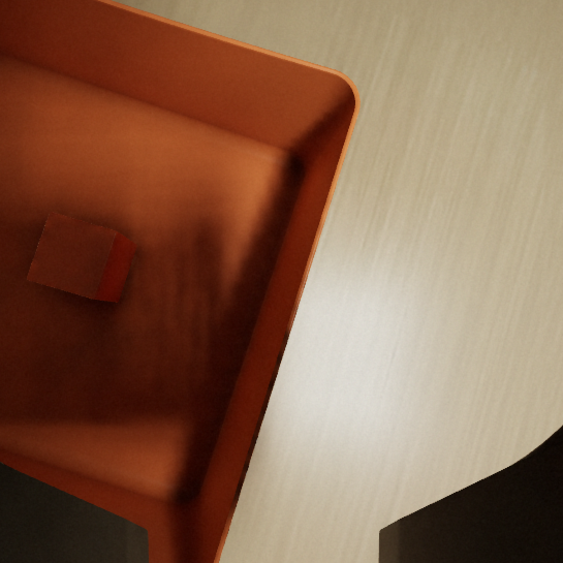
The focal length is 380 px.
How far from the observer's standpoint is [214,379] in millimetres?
185

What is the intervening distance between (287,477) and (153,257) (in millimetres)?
127

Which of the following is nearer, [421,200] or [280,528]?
[280,528]

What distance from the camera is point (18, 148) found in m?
0.188

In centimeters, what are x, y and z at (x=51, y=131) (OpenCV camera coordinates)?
(-11.5, -7.5, 19.0)

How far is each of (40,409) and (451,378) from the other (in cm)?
20.2

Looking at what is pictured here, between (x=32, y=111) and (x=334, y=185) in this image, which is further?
(x=32, y=111)

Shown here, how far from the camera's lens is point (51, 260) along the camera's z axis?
155mm

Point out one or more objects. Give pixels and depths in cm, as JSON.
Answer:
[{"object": "cube", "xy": [61, 263], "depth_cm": 15.5}]

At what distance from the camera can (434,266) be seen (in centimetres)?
20.2

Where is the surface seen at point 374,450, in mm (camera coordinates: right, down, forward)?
(46, 84, 191)

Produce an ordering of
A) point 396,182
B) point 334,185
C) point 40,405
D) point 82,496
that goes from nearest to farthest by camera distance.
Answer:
point 334,185, point 82,496, point 40,405, point 396,182

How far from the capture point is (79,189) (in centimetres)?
18.8

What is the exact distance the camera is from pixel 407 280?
0.657ft

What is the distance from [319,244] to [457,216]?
2.93 inches

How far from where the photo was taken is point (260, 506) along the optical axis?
0.603 feet

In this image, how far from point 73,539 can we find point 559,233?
24.4 centimetres

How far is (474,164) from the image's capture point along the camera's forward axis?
0.209 m
